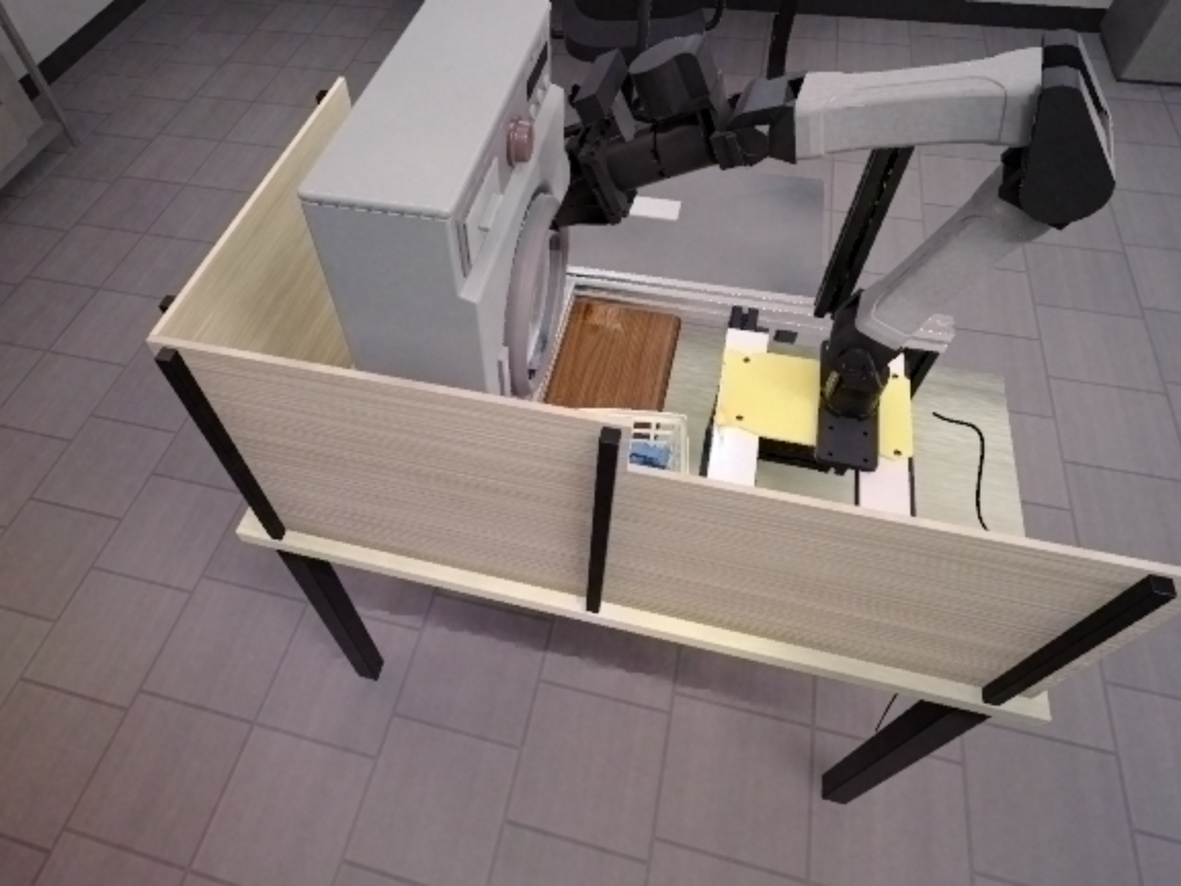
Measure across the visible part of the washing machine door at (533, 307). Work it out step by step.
Real size ≈ 23.6 cm
Edges: (521, 397), (550, 195)
Apparent size = √((550 − 521)² + (397 − 195)²) = 204 px
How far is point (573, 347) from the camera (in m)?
1.163
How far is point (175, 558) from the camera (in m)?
1.975
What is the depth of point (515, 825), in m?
1.557
